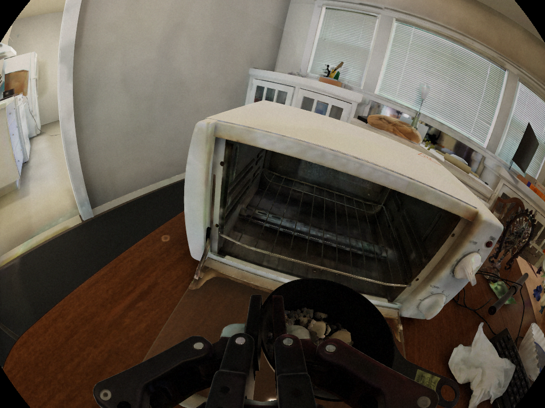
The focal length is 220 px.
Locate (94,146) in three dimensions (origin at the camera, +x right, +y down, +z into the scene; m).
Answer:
(-1.183, -0.380, 1.078)

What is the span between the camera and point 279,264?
29.1cm

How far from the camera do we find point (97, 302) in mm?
193

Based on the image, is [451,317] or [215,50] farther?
[215,50]

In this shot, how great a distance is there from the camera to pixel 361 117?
63.87 inches

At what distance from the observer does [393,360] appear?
9.7cm

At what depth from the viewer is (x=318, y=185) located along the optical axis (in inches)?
17.44

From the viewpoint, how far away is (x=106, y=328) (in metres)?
0.173

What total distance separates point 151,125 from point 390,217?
1.658 meters

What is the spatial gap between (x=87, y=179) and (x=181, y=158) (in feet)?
2.836

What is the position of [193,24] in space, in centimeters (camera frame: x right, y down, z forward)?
(-59.6, -135.8, 117.4)

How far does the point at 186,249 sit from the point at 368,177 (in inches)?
10.63

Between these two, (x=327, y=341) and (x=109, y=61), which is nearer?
(x=327, y=341)

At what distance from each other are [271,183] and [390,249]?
258 millimetres

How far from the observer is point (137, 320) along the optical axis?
0.646ft

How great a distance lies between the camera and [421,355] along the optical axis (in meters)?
0.208

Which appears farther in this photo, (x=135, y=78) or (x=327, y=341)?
(x=135, y=78)

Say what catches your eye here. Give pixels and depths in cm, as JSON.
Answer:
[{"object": "long dark cylinder", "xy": [498, 304], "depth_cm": 22.7}, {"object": "dark openwork ornament", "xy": [509, 244], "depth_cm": 31.1}, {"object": "wire rack", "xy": [337, 272], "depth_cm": 24.0}, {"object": "white crumpled paper towel", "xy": [466, 355], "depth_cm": 17.5}]
